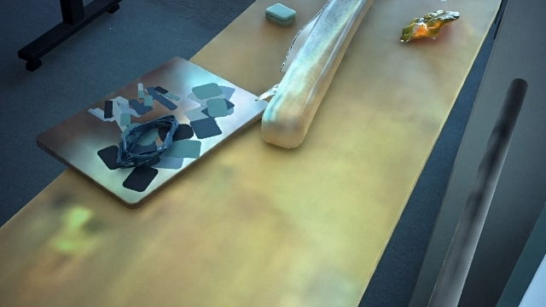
the laptop at (207, 123) observed depth: 103 cm.
the long wrapped package at (326, 38) observed depth: 114 cm.
the small teal case at (271, 14) observed depth: 130 cm.
the crumpled wrapper at (436, 23) observed depth: 128 cm.
point (382, 80) observed depth: 117 cm.
